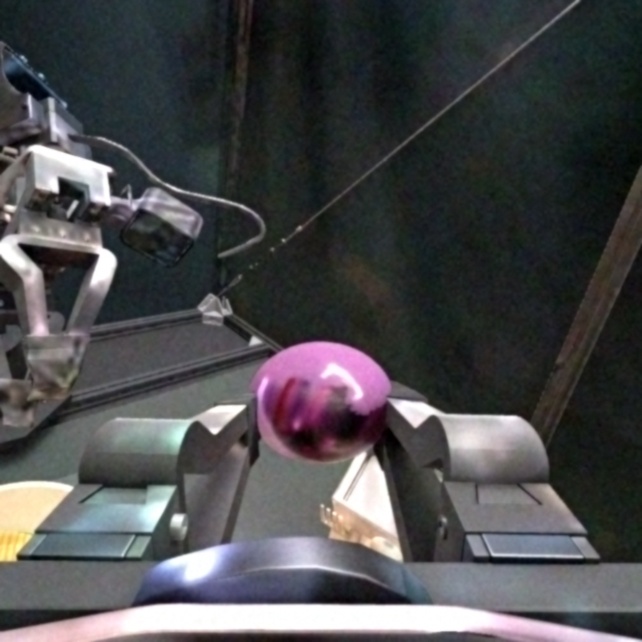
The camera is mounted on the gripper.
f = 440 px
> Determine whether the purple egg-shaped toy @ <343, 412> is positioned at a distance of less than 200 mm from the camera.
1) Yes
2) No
1) Yes
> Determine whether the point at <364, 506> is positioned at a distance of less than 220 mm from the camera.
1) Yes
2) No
2) No
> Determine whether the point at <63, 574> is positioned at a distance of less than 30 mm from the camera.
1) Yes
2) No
2) No
